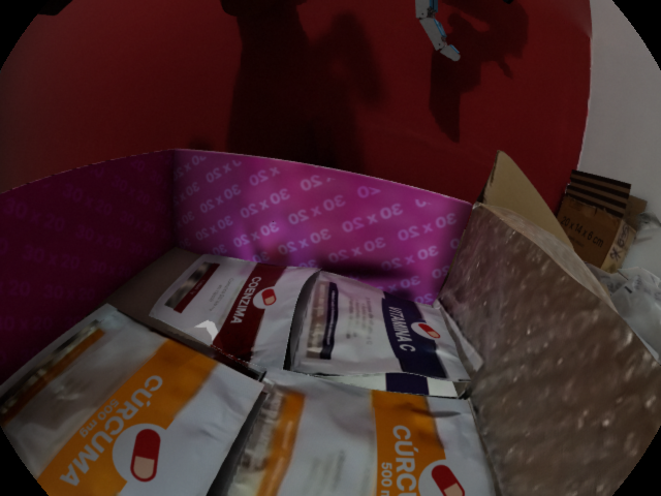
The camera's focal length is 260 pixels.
1. From this vantage point, how far off is point (x=163, y=256)?
about 6.8 inches
2. By how much does the camera's distance to point (x=138, y=171) exceed its distance to point (x=504, y=370)?
about 2.0 inches
3. distance camera point (x=177, y=213)
about 7.1 inches
4. I'm wondering how far point (x=138, y=171) is from point (x=352, y=251).
about 6.0 inches
